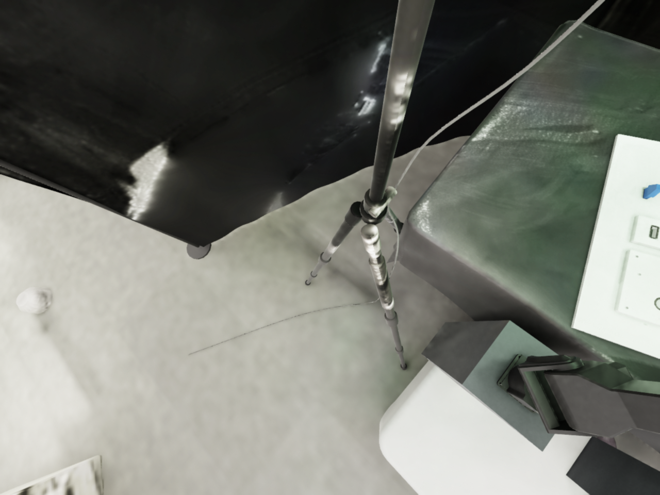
How far is pixel [436, 267] to the light stand at [398, 76], in centimeters? -> Measured in 3D, the distance from pixel [436, 267] to the light stand at [398, 76] is 53.2 cm.
how much behind pixel [567, 375] is pixel [436, 267]
[centimeters] -> The camera's distance to pixel [436, 267] is greater than its distance to pixel [567, 375] by 31.2 cm.
Which one is deeper in the image, the light stand at [398, 76] or pixel [572, 118]? -> Checking pixel [572, 118] against the light stand at [398, 76], the farther from the camera turns out to be pixel [572, 118].
What depth does the camera see pixel [375, 294] at, in centimeters? -> The camera depth at pixel [375, 294] is 126.4 cm.
Straight-line distance, pixel [375, 294] to pixel [193, 246], in centimeters? -> Measured in 3D, the distance from pixel [375, 294] to pixel [193, 246] is 99.7 cm.
